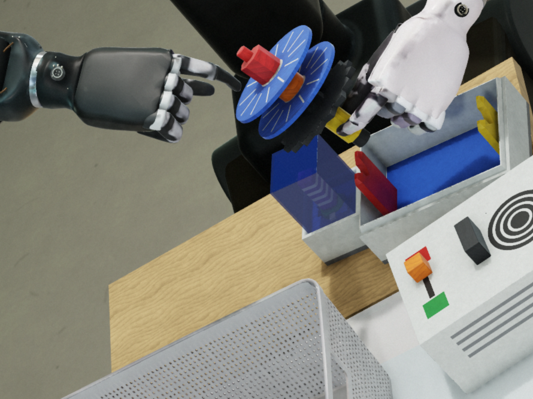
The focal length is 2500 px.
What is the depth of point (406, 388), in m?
2.346
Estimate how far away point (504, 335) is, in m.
2.258
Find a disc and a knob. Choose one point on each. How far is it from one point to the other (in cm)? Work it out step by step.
Disc: at (256, 92), depth ≈ 240.2 cm
Knob: at (256, 64), depth ≈ 238.0 cm
Difference across the image ≈ 2.7 cm
Depth difference = 240.2 - 238.0 = 2.2 cm
Straight-line distance = √(difference across the image² + depth difference²) = √(2.7² + 2.2²) = 3.5 cm
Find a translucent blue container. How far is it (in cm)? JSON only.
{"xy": [332, 196], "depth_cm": 247.5}
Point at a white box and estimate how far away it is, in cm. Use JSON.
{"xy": [517, 225], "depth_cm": 227.4}
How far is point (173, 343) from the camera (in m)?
2.383
